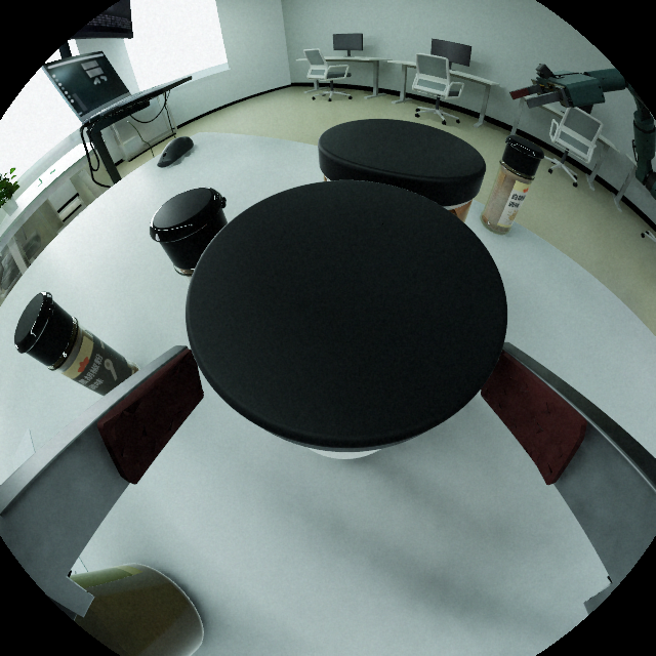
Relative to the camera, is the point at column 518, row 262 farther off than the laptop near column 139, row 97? no
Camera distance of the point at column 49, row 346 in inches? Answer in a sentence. The point at column 49, row 346 sits 3.6 inches from the camera.
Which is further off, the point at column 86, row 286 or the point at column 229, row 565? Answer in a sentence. Between the point at column 86, row 286 and the point at column 229, row 565, the object deeper in the scene is the point at column 86, row 286.
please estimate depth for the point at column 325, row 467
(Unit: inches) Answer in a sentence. Seen from the camera, the point at column 325, row 467 lies at a depth of 5.8 inches.
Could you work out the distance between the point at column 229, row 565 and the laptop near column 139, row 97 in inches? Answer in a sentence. The distance from the point at column 229, row 565 to the laptop near column 139, row 97 is 32.6 inches.
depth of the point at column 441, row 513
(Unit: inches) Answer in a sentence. Along the camera's viewing axis, the point at column 441, row 513 is 5.0 inches out.
